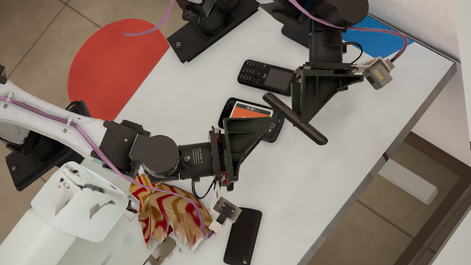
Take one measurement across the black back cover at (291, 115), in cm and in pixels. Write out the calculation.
True size: about 13.6 cm
Opposite edges: (264, 93), (325, 144)
Size in pixels = sqrt((325 - 264)^2 + (144 - 93)^2) = 80 px
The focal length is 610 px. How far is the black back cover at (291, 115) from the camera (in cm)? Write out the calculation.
Depth = focal length * true size / size in pixels = 610 * 13.6 / 80 = 103.7 cm
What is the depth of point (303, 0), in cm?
102.3
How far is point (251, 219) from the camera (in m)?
1.132
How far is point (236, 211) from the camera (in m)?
0.991
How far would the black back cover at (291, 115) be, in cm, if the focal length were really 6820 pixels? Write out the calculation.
Depth = focal length * true size / size in pixels = 6820 * 13.6 / 80 = 1159.4 cm
